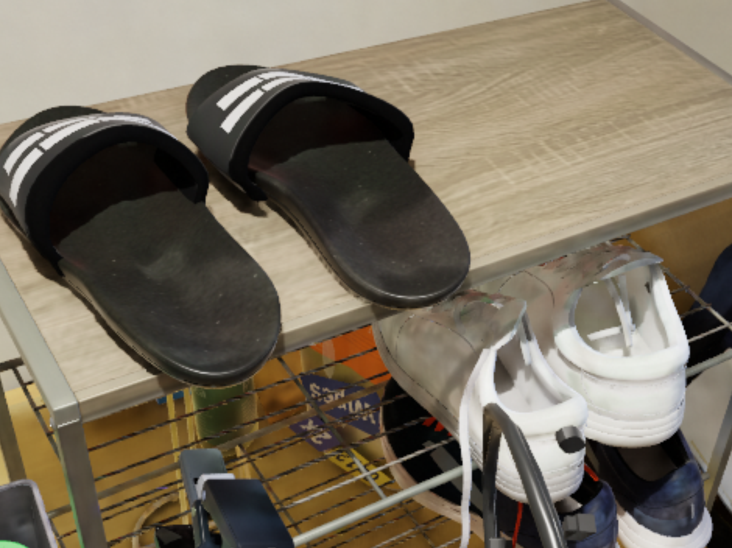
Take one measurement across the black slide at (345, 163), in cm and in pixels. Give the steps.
Actual size ≈ 10.7 cm
Edges: (294, 221), (396, 107)
Size in pixels = √((396 − 294)² + (221 − 107)²) = 153 px
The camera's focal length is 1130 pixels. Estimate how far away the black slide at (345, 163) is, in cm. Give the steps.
Distance from the camera = focal length × actual size / size in pixels = 1130 × 10.7 / 153 = 79.0 cm
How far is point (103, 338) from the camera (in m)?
0.654
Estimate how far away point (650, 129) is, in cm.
90.4
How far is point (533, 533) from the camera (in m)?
1.012
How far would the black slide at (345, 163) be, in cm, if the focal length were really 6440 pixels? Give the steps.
Distance from the camera = focal length × actual size / size in pixels = 6440 × 10.7 / 153 = 450.4 cm
